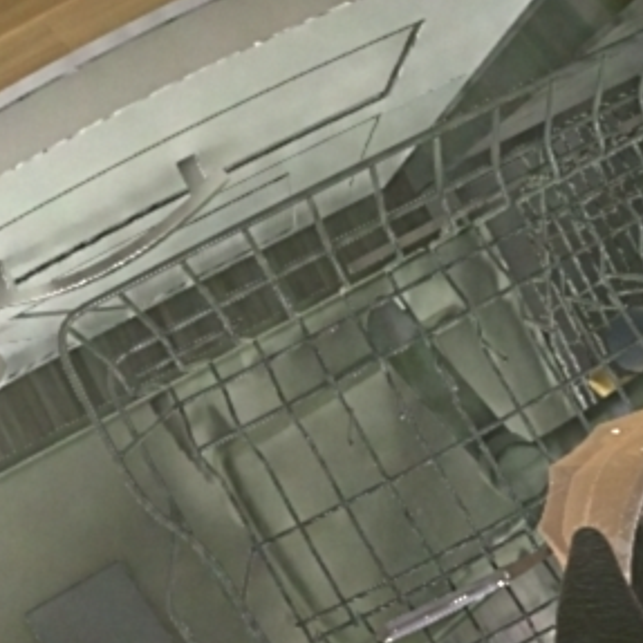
Input: Now determine: the dishwasher rack near (420,357) or the spot at (173,554), which is farther from the camera?
Output: The dishwasher rack near (420,357)
Input: The spot at (453,39) — depth? Measure in centimeters.
Output: 32.7 cm
Input: Need depth of the spot at (245,63) from the camera. Measure in centimeters.
Output: 22.9 cm
Input: the depth at the spot at (444,30)? Measure in centimeters.
Output: 30.3 cm
Input: Who's farther from the camera here, the spot at (140,178) or the spot at (204,77)?
Output: The spot at (140,178)
Input: Looking at this photo, what's the depth of the spot at (77,77)? Measure in centimeters.
Output: 21.6 cm
Input: what is distance between the spot at (140,178) and the spot at (204,77)
Measure in centimeters.
Output: 10.9 cm
Input: I need the actual distance from the dishwasher rack near (420,357) to the spot at (444,30), not the on-screen one. Measure in centimeters.
Output: 24.8 cm
